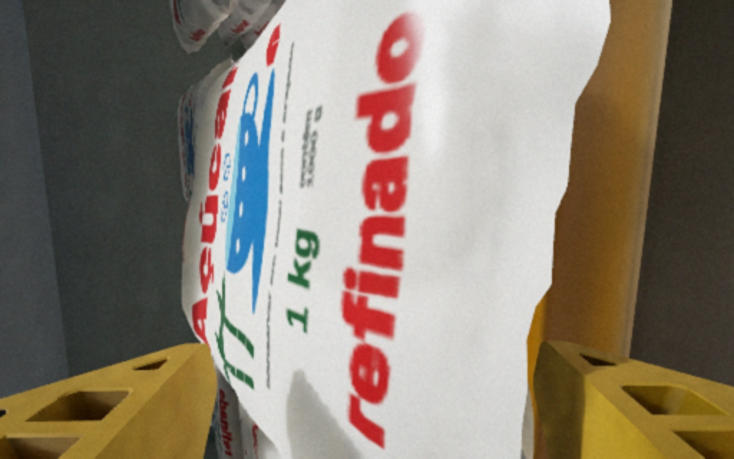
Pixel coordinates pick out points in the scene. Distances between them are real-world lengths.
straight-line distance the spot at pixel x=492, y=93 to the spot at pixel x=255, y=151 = 8.3 cm
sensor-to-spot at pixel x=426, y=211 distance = 7.2 cm
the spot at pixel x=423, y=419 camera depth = 7.5 cm
